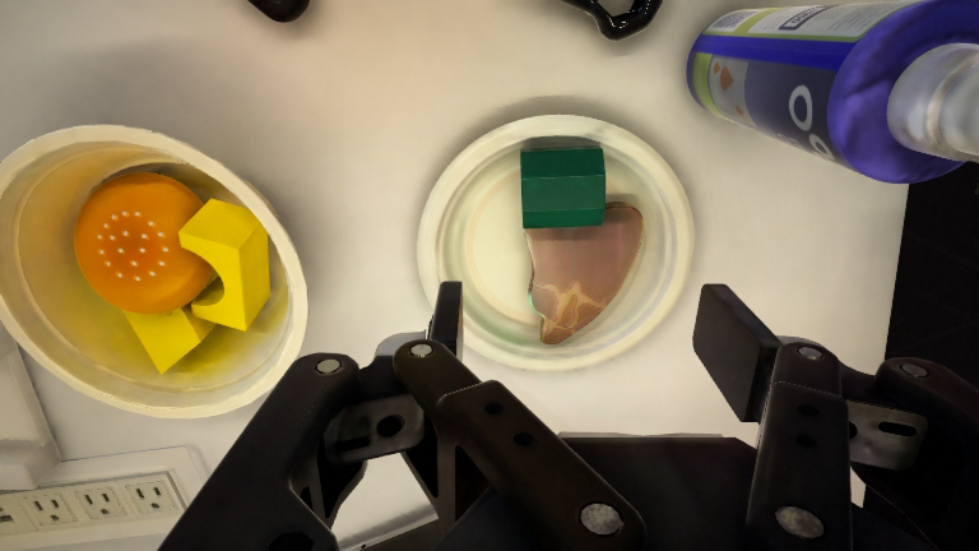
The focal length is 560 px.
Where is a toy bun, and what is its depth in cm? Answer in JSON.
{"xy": [144, 216], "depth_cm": 27.8}
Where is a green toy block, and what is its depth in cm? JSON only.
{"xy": [557, 194], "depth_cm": 26.6}
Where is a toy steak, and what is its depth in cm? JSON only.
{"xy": [595, 259], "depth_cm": 31.1}
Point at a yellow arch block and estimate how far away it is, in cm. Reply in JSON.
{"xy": [216, 240], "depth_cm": 26.5}
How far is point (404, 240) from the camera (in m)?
0.321
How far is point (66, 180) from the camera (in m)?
0.271
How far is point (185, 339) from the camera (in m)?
0.296
